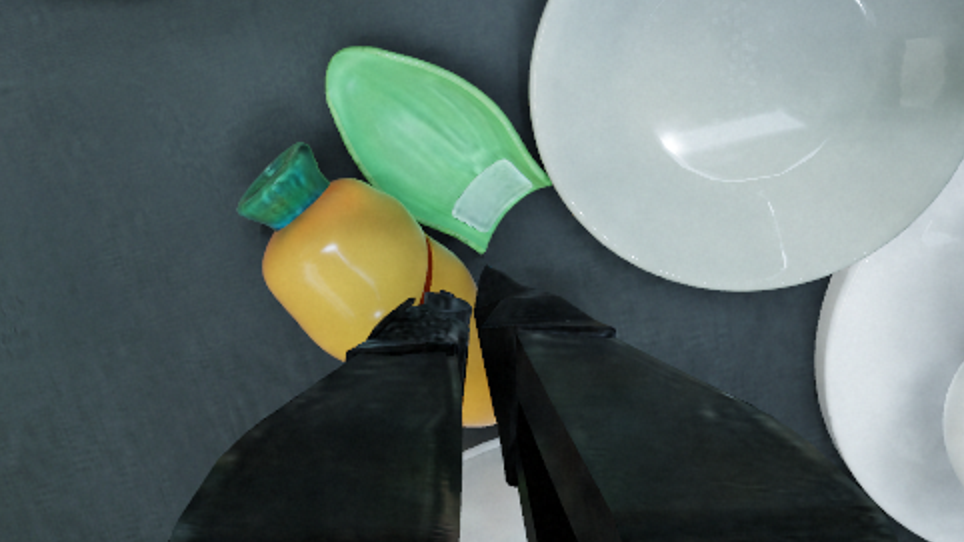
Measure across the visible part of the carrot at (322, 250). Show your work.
True span ~ 3.4 cm
Endpoints: (271, 291), (390, 196)
Span in pixels = sqrt((390 - 271)**2 + (291 - 196)**2) = 152 px
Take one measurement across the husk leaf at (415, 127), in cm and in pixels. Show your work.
True span ~ 5.6 cm
Endpoints: (338, 50), (503, 215)
Span in pixels = sqrt((503 - 338)**2 + (215 - 50)**2) = 233 px
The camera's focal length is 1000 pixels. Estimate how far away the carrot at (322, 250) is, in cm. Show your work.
Distance from the camera = focal length * true span / span in pixels = 1000 * 3.4 / 152 = 22.4 cm
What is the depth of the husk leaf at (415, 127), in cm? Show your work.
Distance from the camera = focal length * true span / span in pixels = 1000 * 5.6 / 233 = 24.0 cm
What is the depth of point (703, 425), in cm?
8.8
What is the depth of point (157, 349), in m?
0.261
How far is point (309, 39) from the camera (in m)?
0.231
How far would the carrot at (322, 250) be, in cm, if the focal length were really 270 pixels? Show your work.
Distance from the camera = focal length * true span / span in pixels = 270 * 3.4 / 152 = 6.0 cm
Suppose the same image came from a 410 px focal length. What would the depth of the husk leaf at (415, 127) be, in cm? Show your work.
Distance from the camera = focal length * true span / span in pixels = 410 * 5.6 / 233 = 9.9 cm
